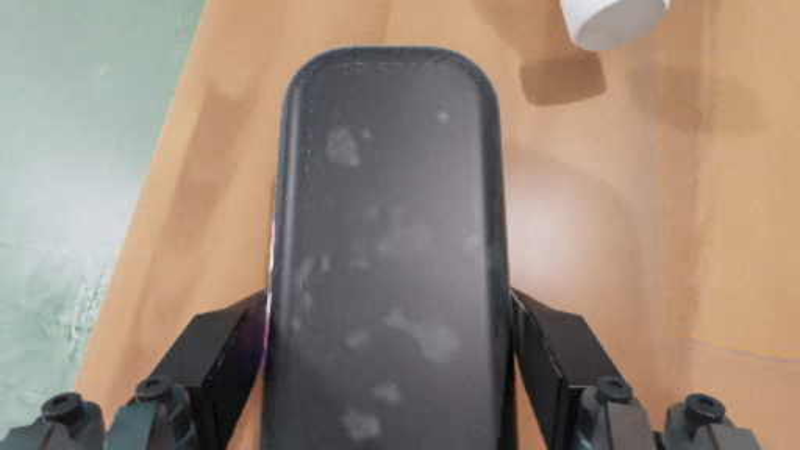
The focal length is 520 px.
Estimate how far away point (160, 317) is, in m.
0.17
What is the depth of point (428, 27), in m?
0.20
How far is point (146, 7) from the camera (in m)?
1.06
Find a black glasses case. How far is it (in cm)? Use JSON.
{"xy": [414, 282], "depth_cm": 12.7}
